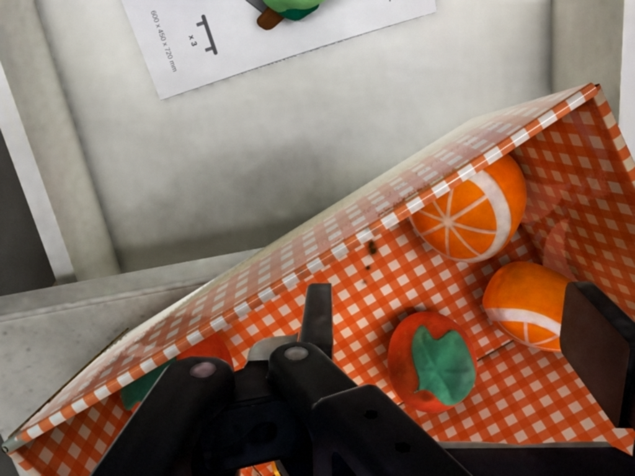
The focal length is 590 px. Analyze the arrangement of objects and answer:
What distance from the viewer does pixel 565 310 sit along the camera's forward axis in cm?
16.3

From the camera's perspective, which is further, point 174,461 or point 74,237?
point 74,237

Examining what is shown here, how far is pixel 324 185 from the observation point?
477mm

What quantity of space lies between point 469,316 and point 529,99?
8.49 inches

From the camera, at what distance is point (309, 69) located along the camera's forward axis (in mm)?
442

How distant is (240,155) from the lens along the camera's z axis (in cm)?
46.0

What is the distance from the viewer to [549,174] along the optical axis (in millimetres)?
266

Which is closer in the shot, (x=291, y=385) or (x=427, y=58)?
(x=291, y=385)

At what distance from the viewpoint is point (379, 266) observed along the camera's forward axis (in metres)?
0.326

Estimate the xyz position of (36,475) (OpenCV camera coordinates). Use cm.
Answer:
(-11.3, 9.5, 23.6)

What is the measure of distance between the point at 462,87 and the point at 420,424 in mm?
260

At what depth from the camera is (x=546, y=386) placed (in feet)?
1.058

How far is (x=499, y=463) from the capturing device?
3.72 inches

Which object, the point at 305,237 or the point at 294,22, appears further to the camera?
the point at 294,22

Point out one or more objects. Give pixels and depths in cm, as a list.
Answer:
- small red plush (431, 372): 29.4 cm

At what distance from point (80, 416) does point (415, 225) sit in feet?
0.591

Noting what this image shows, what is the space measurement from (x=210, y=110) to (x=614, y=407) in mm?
369

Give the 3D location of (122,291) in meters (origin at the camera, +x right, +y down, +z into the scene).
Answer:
(-0.106, 0.029, 0.322)
